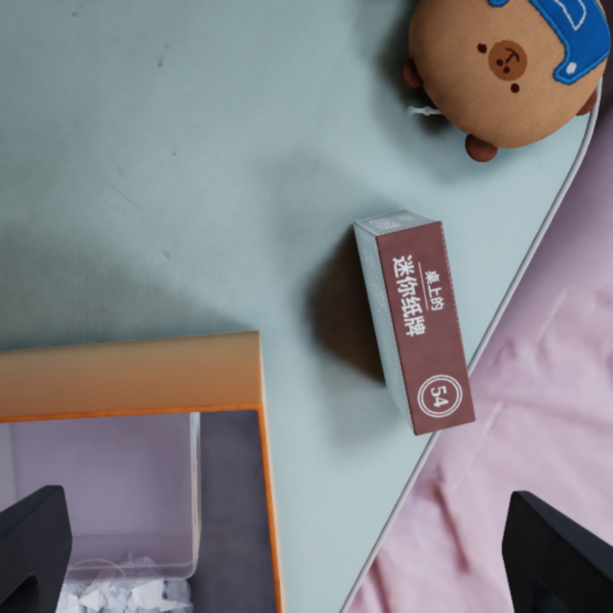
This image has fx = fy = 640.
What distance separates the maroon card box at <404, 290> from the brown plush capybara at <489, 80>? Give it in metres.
0.063 metres.
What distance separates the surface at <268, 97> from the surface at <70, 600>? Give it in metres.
0.177 metres.
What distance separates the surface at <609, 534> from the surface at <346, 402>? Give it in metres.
0.212 metres.
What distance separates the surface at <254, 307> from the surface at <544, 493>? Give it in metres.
0.211 metres.
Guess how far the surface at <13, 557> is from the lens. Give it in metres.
0.091 metres.
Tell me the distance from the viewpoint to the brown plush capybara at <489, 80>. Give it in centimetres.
17.9 centimetres.
